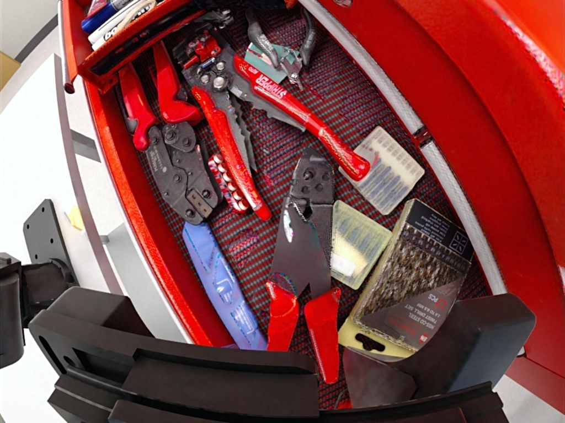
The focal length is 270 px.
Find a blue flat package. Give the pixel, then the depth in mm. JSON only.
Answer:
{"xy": [223, 296], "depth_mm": 202}

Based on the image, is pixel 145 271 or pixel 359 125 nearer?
pixel 359 125

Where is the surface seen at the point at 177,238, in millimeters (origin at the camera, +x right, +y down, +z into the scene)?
(-86, 22, 215)

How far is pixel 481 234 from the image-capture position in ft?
0.41

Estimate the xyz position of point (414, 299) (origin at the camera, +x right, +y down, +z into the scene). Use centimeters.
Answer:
(9.8, 6.5, 18.0)

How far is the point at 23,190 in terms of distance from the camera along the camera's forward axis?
0.24m

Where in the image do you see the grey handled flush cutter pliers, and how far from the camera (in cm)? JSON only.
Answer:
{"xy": [304, 53], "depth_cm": 20.9}

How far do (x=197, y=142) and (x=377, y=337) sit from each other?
21.1 cm

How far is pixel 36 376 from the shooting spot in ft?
0.73

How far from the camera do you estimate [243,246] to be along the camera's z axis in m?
0.21

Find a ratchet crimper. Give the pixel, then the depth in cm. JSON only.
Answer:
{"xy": [177, 184], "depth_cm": 20.4}

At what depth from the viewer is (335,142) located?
0.19 meters

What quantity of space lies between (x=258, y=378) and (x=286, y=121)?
0.617ft

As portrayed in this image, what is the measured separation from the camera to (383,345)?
196 millimetres

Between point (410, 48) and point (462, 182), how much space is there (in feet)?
0.24

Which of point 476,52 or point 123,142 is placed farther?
point 123,142

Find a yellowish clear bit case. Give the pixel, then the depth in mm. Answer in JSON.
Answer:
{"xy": [361, 239], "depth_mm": 193}

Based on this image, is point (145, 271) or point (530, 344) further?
point (145, 271)

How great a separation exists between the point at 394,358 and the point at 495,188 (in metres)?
0.09

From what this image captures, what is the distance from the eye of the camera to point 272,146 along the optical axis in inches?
8.47

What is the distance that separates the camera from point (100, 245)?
0.24m

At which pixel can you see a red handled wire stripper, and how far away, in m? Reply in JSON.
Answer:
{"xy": [219, 104], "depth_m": 0.205}
